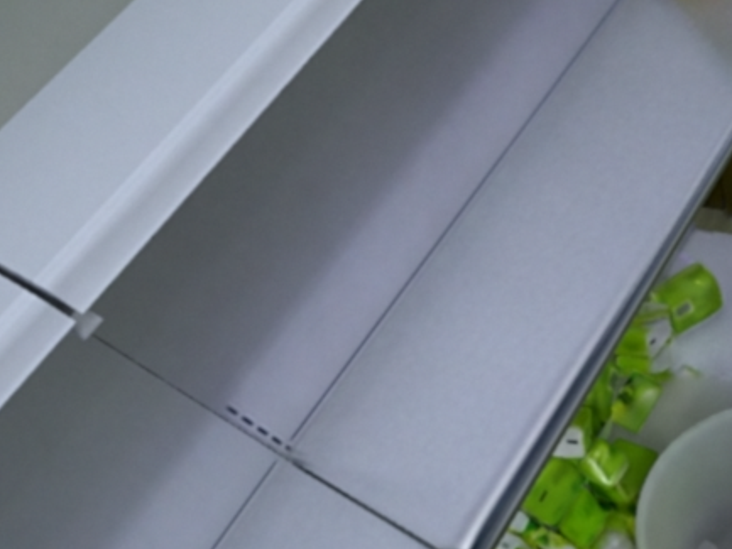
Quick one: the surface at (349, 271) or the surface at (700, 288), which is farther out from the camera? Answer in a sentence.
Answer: The farther one is the surface at (700, 288).
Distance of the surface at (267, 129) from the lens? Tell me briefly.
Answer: 70.2 centimetres or so.
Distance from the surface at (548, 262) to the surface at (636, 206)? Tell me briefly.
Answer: Roughly 12.3 centimetres.
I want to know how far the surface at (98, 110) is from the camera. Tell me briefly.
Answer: 49.3 centimetres or so.
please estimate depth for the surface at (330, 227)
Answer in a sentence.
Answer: It's 76.8 centimetres away.
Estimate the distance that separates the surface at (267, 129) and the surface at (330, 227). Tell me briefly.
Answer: ~12.1 centimetres
